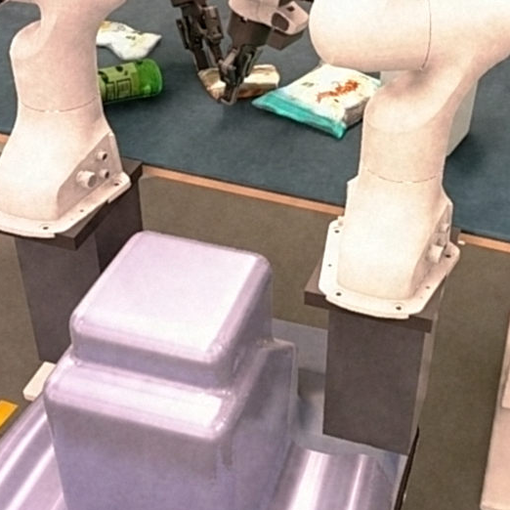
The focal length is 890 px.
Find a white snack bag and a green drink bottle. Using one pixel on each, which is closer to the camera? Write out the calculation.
White snack bag: at (117, 36), depth ≈ 172.8 cm
Green drink bottle: at (135, 79), depth ≈ 153.4 cm
Comparison: 153.4 < 172.8
Answer: green drink bottle
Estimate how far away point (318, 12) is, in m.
1.01
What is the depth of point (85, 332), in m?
1.08
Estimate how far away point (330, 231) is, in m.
1.25
